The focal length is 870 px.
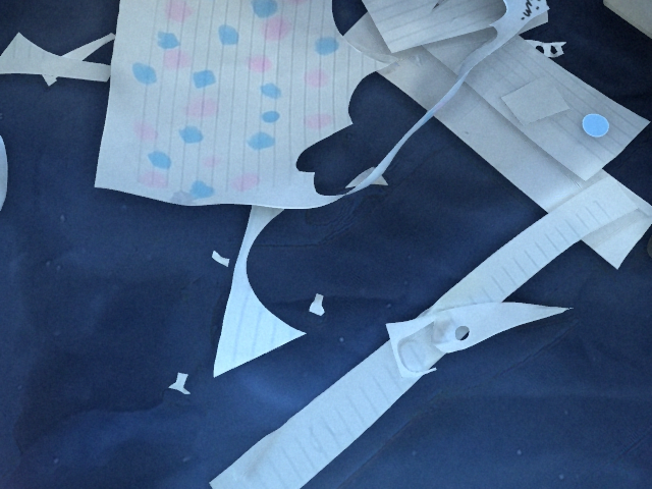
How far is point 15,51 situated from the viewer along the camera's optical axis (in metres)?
0.465

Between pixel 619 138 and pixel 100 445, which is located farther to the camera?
pixel 619 138

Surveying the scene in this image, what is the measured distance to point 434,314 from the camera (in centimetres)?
42.4

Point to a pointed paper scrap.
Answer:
[489, 321]

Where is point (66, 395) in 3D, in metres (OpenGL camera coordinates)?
(-0.121, -0.071, -0.408)

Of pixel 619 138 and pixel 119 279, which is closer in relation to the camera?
pixel 119 279

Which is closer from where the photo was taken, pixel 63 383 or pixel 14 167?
pixel 63 383

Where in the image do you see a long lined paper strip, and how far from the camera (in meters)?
(356, 395), 0.414 meters

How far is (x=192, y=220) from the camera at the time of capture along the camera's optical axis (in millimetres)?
442

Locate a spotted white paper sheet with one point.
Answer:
[236, 65]

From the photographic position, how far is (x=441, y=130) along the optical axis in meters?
0.469

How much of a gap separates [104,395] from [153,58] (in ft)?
0.585

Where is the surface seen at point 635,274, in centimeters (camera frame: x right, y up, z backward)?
(15.9, -1.5, -44.9)

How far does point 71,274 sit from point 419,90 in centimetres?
20.5

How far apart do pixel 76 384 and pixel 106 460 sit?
39 millimetres

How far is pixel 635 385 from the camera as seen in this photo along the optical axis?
0.429m

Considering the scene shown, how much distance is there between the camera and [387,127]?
0.468m

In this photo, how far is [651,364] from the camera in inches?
17.05

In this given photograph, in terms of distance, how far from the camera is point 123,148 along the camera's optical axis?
437 millimetres

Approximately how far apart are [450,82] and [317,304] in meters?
0.145

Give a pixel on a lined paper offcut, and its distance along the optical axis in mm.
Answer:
[526,60], 484 mm

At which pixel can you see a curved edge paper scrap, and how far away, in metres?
[248, 324], 0.423 metres
